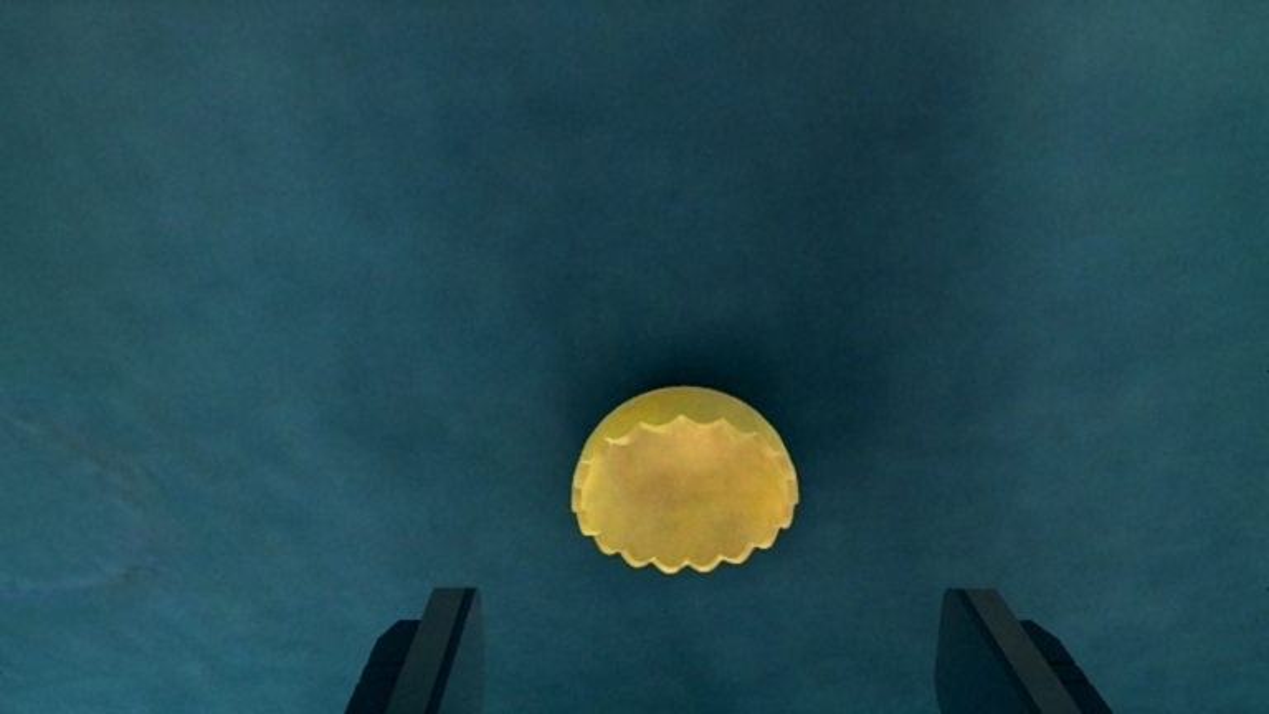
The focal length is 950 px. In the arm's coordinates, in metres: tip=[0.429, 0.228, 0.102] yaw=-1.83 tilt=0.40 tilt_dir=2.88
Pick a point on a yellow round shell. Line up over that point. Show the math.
Yellow round shell: pixel (676, 476)
Spot straight below the gripper: (694, 397)
Gap right in the image ≈ -0.003 m
Gap up in the image ≈ -0.028 m
Image right, in the arm's axes = (cos(yaw), sin(yaw)) = (cos(-1.83), sin(-1.83)) = (-0.256, -0.967)
Image up, in the arm's axes = (-sin(yaw), cos(yaw)) = (0.967, -0.256)
Move = gap right × image right + gap up × image up = -0.003 × (-0.256, -0.967) + (-0.028) × (0.967, -0.256) = (-0.026, 0.010) m
Goal = tip + move = (0.429, 0.228) + (-0.026, 0.010) = (0.403, 0.238) m
Distance to move = √((-0.026)² + 0.010²) = 0.028 m
Already lined up (within 0.02 m)? 0.028 ≥ 0.02, so no
